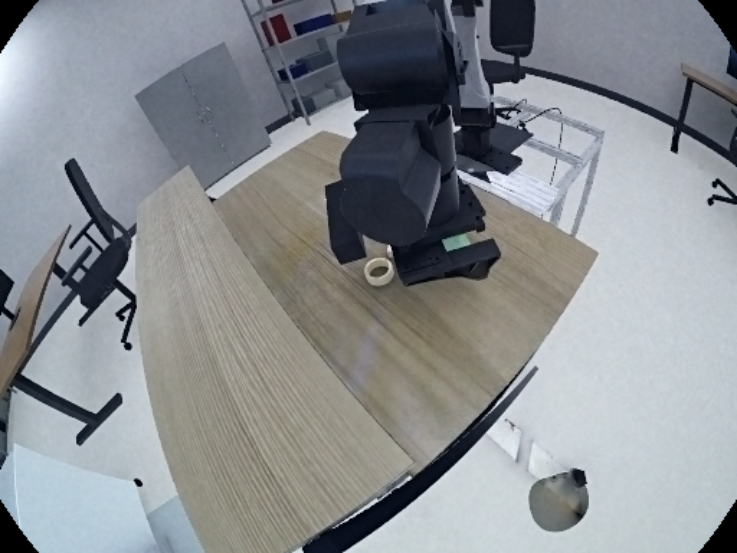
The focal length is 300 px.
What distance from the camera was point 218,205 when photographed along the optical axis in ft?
2.34

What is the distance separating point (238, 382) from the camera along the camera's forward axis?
226 mm

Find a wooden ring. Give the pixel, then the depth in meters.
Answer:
[380,280], 0.411 meters

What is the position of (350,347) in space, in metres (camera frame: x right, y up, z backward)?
(-0.023, -0.091, -0.373)

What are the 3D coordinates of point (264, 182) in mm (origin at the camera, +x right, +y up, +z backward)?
(-272, 245, -713)

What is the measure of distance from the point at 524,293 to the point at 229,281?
0.36m

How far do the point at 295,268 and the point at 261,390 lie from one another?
0.954ft

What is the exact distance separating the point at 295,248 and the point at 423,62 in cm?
41.7

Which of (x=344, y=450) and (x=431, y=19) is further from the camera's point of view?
(x=344, y=450)

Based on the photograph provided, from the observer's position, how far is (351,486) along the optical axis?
0.16 m

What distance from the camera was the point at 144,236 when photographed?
1.502 ft

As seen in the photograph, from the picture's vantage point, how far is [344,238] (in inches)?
9.77

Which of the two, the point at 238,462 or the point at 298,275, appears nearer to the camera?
the point at 238,462

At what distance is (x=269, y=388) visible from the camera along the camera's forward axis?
21.7cm

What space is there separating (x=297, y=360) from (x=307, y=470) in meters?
0.09

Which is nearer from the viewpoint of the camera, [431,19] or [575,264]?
[431,19]

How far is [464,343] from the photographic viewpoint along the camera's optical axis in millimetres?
338

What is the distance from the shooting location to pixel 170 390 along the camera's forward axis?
23.5 centimetres
